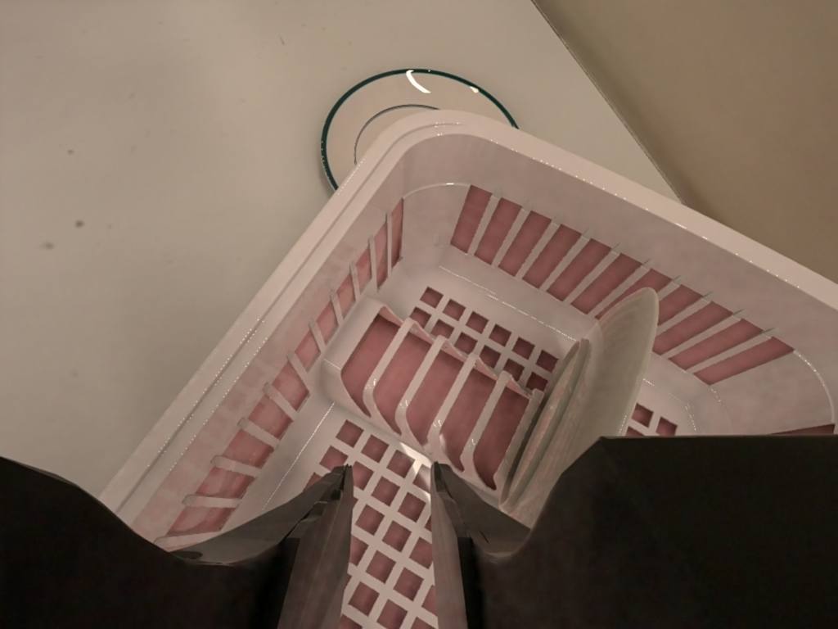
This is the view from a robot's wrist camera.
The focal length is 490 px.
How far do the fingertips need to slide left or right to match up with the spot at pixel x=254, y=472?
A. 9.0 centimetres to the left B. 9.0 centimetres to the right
A
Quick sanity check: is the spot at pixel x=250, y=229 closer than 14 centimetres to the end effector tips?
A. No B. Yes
A
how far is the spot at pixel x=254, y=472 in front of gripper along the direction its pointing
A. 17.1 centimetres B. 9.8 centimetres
B
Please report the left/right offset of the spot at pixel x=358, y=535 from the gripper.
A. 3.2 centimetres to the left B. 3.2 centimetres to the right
A
